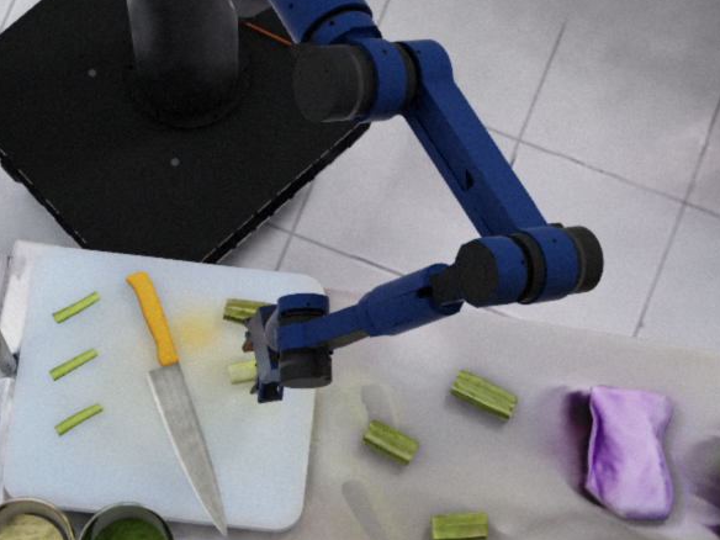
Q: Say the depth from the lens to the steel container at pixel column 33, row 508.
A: 10.4 feet.
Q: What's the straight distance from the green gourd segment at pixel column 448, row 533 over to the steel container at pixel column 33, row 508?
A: 1.8 feet.
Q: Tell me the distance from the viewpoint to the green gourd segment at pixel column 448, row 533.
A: 10.5 feet.
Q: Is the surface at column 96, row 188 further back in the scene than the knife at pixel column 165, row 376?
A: Yes.
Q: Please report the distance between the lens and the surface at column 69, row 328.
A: 10.6 feet.
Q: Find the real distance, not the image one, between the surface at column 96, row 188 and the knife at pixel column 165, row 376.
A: 2.2 feet.
